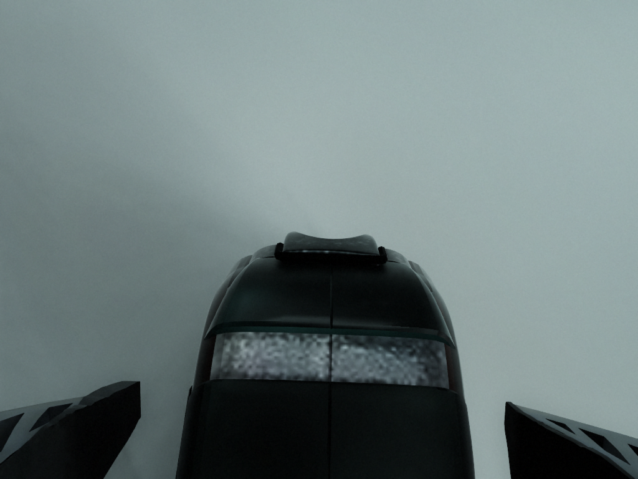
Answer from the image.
Q1. Please tell me the depth of pixel (508, 393) as seen from the camera.
a) 16.0 cm
b) 71.5 cm
c) 33.8 cm
d) 7.5 cm
A1. a)

Q2. how far away is pixel (571, 416) from pixel (508, 393)
Report lengths in centimetres.
A2. 1.8 cm

Q3. How far is pixel (149, 259) from where the picture was taken?
a) 27.7 cm
b) 17.9 cm
A3. b)

Q4. Pixel (485, 38) to pixel (33, 130), how far?
a) 18.8 cm
b) 11.0 cm
A4. a)

Q5. Which is nearest the camera out of pixel (571, 416) and pixel (33, 130)?
a) pixel (33, 130)
b) pixel (571, 416)
A5. b)

